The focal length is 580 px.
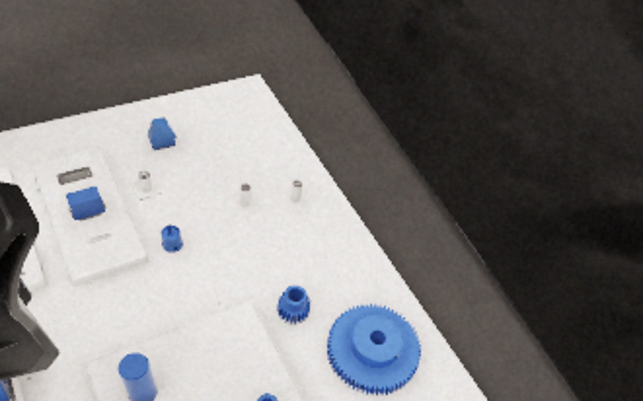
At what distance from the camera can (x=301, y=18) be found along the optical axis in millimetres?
643

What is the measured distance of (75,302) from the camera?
38.3cm

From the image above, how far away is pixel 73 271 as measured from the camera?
1.276ft

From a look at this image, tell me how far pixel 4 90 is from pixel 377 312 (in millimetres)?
376

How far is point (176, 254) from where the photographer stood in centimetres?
41.7

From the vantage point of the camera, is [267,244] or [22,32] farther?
[22,32]

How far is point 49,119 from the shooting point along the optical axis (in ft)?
1.640

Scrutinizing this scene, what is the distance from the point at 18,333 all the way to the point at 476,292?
309 mm

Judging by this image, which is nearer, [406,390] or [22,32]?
[406,390]

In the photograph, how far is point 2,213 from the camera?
0.175 m

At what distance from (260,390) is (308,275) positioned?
10.0cm

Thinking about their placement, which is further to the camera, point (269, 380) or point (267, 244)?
point (267, 244)

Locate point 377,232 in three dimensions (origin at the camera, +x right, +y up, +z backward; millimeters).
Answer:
(44, -27, -459)

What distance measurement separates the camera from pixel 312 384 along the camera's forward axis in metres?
0.363

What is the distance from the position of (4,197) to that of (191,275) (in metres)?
0.233

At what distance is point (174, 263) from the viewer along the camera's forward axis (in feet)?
1.351

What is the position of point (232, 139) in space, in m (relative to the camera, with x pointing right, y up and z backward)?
(-0.075, 0.051, -0.501)
